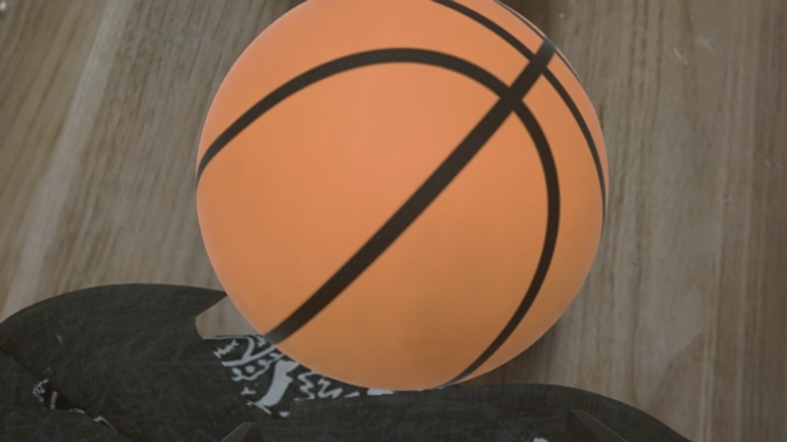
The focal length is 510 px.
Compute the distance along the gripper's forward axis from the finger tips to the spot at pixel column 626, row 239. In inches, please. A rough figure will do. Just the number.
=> 4
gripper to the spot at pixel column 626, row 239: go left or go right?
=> right
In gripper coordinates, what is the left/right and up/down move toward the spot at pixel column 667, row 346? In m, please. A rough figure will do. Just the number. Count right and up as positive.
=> 0.11, -0.04
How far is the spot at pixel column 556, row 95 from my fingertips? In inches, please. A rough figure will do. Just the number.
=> 3
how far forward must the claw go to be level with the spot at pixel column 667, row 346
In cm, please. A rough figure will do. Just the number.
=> 9
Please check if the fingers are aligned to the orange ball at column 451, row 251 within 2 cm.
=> no
